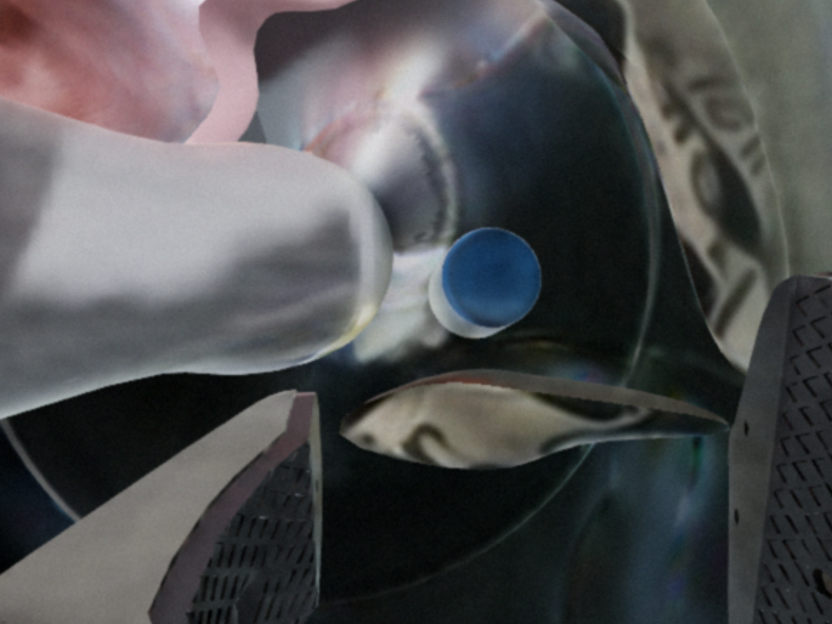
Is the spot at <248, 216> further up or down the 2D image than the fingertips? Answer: up
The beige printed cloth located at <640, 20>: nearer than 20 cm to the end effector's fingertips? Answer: yes
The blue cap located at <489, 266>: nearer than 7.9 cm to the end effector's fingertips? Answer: no
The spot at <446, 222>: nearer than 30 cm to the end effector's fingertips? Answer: yes
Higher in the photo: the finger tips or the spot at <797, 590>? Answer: the finger tips
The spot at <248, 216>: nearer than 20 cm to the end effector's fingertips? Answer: yes
